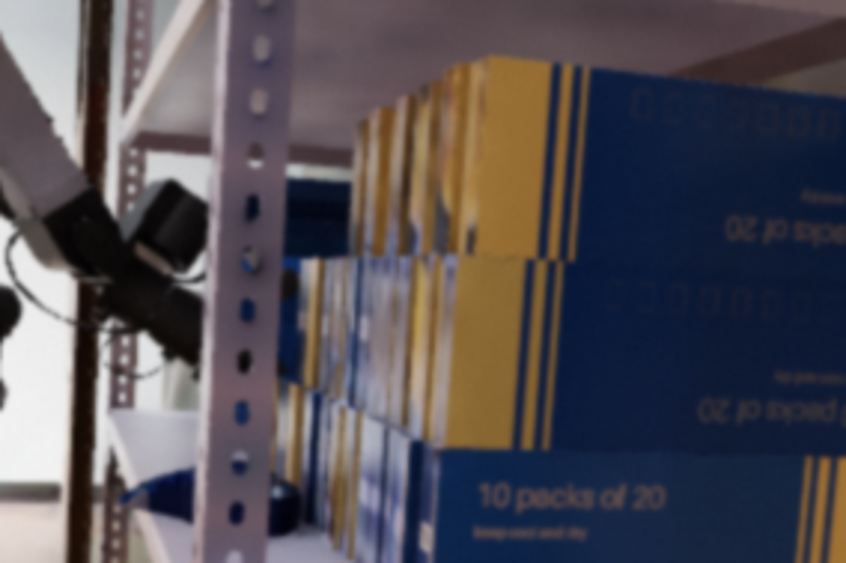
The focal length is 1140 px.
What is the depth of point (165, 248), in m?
1.004
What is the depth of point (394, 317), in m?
0.686
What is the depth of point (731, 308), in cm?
62.2
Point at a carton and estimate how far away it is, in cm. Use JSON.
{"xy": [537, 358], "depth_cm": 59.7}
